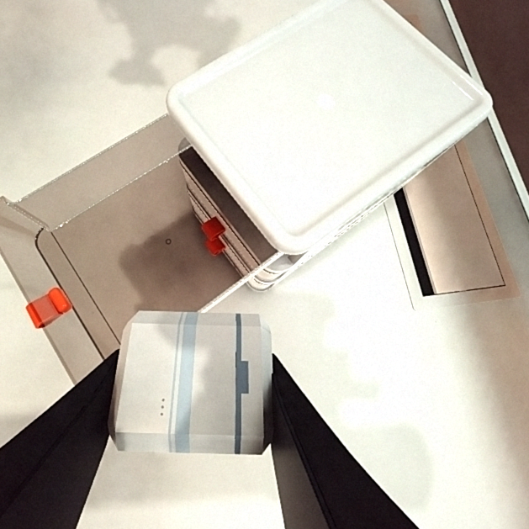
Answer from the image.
### Is the small drawer cabinet at column 317, row 145 left or right of the robot hand?
right

### How far above or below the gripper's pointing line does the small drawer cabinet at column 317, row 145 sit in the in-hand camera in cm?
up by 7.2

### Determine the lateral and vertical displacement of the end effector required to align it with pixel column 337, row 66 in the gripper's frame. In cm, please.
right by 8.1, up by 11.6

### In the direction the gripper is pointing, how far off is the small drawer cabinet at column 317, row 145 in cm?
10.2

